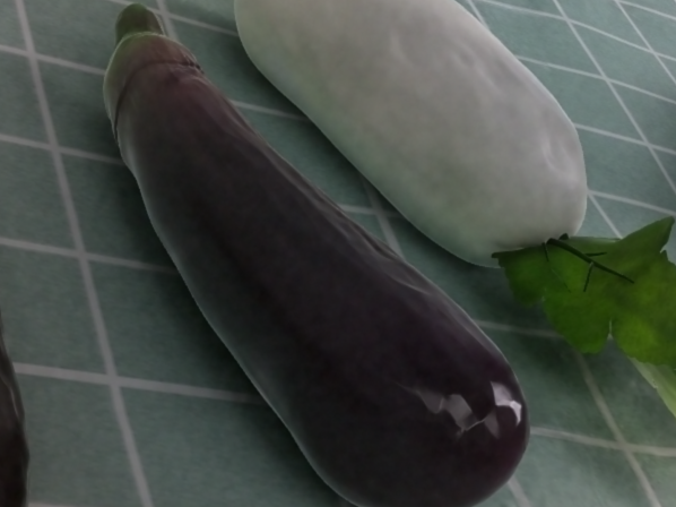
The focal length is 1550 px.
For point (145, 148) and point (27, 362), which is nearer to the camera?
point (27, 362)

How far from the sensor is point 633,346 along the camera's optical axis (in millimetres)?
381

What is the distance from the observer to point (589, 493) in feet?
1.22

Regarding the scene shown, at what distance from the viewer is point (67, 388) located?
31.8 centimetres

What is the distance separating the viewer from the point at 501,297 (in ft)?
1.39

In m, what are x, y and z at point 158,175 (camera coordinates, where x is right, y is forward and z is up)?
(-0.041, 0.354, 0.018)

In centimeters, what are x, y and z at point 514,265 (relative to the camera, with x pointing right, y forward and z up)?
(4.6, 40.5, -0.3)

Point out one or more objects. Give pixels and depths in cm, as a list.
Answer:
- white radish (418, 91): 41.1 cm

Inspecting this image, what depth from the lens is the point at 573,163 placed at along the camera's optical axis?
41.4 centimetres

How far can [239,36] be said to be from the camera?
1.544ft

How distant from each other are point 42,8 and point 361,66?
0.09m

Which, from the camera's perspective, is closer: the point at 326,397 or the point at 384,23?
the point at 326,397

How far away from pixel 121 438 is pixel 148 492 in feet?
0.05

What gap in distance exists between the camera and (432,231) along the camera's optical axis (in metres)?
0.42

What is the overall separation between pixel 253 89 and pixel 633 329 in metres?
0.14

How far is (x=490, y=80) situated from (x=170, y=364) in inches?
5.03

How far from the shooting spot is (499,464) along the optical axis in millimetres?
306
